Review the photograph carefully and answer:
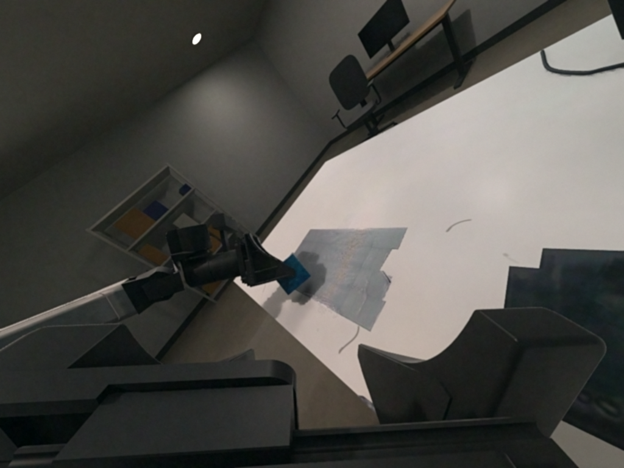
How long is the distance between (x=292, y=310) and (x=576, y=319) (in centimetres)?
37.6

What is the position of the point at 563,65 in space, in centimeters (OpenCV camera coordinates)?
(45.6, -30.6, 35.2)

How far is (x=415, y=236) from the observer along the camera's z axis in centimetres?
32.3

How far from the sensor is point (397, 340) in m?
0.24

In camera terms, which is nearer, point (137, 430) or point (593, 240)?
point (137, 430)

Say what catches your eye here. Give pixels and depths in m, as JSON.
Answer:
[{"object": "blue cube", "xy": [287, 285], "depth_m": 0.381}]

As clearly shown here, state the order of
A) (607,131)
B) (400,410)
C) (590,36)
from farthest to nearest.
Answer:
(590,36) → (607,131) → (400,410)

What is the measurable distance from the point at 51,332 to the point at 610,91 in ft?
1.82

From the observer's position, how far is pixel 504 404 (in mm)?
44

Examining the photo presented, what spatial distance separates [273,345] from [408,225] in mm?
1554

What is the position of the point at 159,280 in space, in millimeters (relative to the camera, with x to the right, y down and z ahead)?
(-258, 78, 329)

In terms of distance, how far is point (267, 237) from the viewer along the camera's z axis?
2.855ft

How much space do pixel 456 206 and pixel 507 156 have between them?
112 mm

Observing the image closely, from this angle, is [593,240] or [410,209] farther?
[410,209]

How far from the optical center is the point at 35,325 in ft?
0.87

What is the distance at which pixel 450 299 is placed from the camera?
0.751 ft

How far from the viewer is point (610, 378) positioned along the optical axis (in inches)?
5.23

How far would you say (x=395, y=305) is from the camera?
26.9cm
